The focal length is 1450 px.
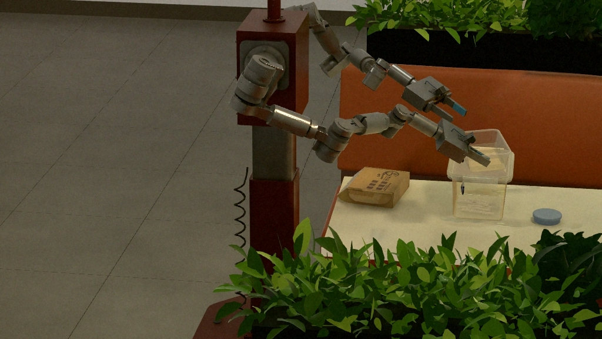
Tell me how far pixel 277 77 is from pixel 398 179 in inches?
30.23

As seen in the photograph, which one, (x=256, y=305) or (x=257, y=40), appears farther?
(x=256, y=305)

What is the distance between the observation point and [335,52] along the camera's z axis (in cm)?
482.2

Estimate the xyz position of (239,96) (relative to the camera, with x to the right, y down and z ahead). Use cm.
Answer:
(-16.9, -19.9, 398.7)

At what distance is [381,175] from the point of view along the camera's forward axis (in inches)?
182.20

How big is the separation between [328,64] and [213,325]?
95.2 centimetres

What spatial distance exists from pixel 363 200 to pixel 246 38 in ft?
2.167

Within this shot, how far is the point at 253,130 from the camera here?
4378 millimetres

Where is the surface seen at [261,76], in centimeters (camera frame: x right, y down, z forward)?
(-10.8, -25.4, 395.7)

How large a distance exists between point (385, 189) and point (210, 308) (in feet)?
2.448

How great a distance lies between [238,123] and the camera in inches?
169.24

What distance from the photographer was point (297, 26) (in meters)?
4.250

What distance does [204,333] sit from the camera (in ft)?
15.209

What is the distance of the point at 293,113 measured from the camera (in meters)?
4.064

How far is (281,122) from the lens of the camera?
404.4cm

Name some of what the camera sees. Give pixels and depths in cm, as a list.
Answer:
- clear plastic storage box [480,193]: 438.4 cm
- blue disc [554,219]: 436.7 cm
- brown cardboard box [365,183]: 455.9 cm

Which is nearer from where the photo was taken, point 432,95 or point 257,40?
point 257,40

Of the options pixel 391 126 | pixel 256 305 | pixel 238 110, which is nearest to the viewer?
pixel 238 110
